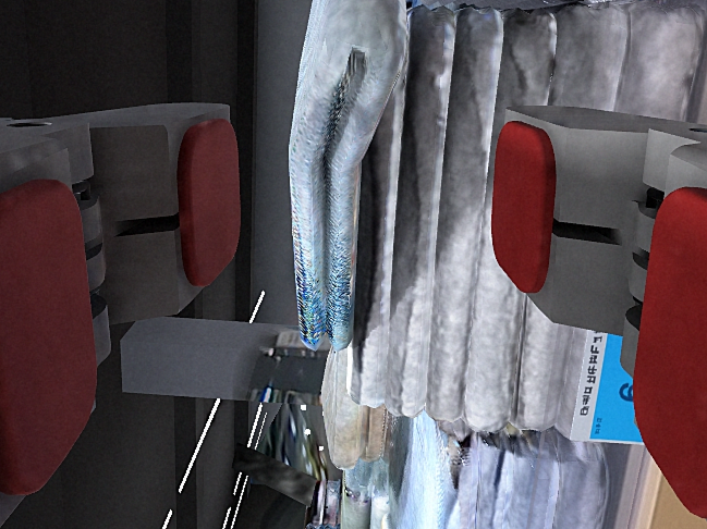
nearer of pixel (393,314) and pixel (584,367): Pixel (584,367)
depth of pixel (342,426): 47.8 centimeters
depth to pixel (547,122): 10.8 centimeters
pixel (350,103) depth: 16.9 centimeters
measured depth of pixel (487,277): 24.4 centimeters
